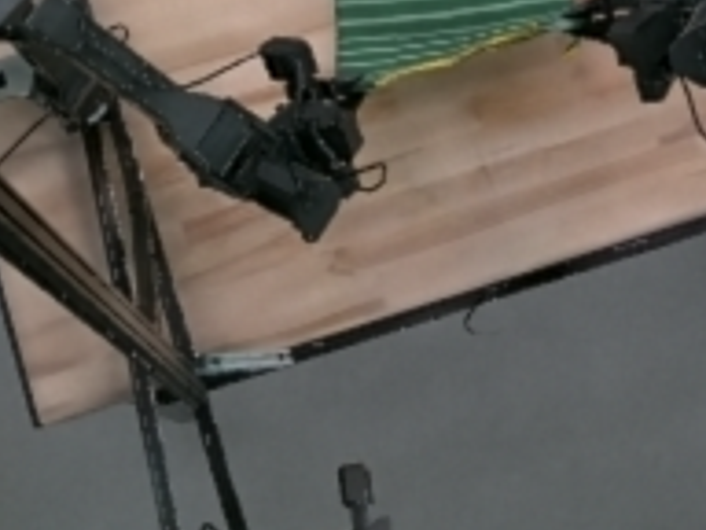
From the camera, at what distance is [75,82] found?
4.618 ft

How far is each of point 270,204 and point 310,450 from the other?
1175 millimetres

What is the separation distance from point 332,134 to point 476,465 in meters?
1.205

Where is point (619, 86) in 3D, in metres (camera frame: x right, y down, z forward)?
(0.335, -0.224, 1.569)

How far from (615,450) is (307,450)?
0.580 metres

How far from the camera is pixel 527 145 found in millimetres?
1557

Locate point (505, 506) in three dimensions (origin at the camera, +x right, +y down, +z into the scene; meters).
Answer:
(0.285, 0.448, 2.334)

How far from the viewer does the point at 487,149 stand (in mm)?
1557

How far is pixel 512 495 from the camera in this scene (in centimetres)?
233.8

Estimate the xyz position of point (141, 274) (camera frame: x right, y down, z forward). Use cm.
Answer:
(-22.8, 1.0, 138.7)

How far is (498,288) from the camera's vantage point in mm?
1489

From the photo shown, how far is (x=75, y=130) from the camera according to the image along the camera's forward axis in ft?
5.077

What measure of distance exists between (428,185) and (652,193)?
27.8 cm

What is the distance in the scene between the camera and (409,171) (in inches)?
61.19

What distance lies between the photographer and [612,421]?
7.738ft

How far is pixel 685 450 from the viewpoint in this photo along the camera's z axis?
2345 mm
